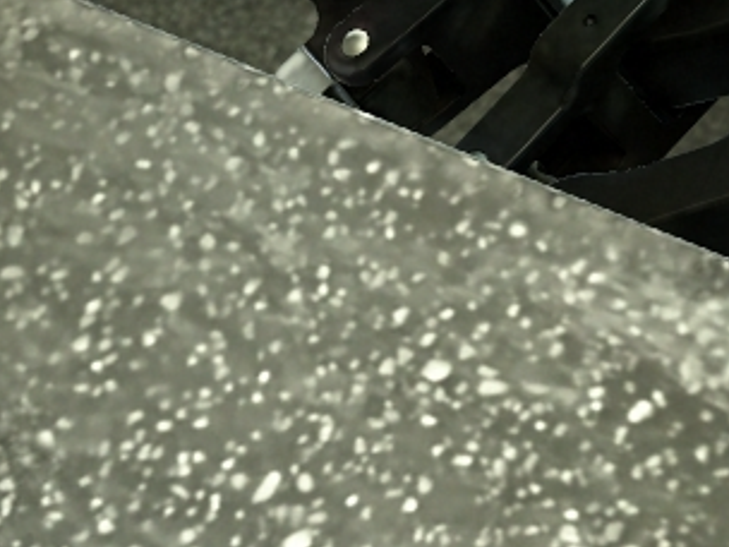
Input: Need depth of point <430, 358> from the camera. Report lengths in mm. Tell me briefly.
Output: 879 mm, roughly.
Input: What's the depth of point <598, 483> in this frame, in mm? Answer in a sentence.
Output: I'd say 864 mm.
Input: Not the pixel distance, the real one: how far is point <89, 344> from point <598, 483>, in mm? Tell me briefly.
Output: About 82 mm.
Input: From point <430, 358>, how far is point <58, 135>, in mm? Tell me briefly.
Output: Roughly 72 mm.
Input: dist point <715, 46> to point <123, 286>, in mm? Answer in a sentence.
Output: My estimate is 130 mm.
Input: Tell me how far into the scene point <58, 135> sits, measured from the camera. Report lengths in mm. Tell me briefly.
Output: Close to 912 mm.
